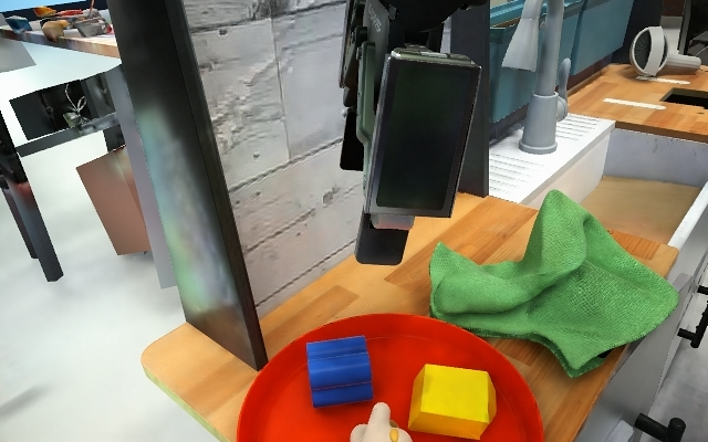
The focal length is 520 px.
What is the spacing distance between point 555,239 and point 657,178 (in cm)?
47.8

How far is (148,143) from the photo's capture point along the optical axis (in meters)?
0.349

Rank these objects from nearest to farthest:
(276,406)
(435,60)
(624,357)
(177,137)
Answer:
(435,60), (177,137), (276,406), (624,357)

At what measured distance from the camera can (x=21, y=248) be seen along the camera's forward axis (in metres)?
1.765

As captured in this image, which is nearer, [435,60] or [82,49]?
[435,60]

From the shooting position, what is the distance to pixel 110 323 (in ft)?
4.499

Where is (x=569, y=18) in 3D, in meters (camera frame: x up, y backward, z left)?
(0.290, -0.746, -0.308)

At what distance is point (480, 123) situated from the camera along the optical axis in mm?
561

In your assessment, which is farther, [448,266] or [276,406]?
[448,266]

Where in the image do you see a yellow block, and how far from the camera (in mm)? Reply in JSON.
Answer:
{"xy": [465, 400], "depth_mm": 324}

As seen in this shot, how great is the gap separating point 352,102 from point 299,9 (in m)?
0.133

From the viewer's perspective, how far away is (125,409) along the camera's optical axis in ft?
3.639

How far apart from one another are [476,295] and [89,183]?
1.415 meters

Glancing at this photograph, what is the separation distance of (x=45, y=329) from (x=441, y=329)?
1326 mm

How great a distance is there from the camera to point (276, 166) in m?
0.410

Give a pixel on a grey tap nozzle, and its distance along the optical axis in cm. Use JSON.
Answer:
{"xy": [527, 27], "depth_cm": 57.4}

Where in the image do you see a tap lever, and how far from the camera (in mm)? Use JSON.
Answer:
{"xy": [562, 88], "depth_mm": 713}

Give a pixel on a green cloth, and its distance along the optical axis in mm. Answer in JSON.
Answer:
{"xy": [582, 294], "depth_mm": 394}

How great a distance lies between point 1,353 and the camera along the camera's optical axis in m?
1.299

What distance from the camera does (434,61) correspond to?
0.574 ft

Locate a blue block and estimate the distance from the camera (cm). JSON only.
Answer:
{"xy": [328, 374], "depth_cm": 33.1}

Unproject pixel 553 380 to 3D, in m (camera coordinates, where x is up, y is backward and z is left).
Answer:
(-0.111, -0.361, -0.138)
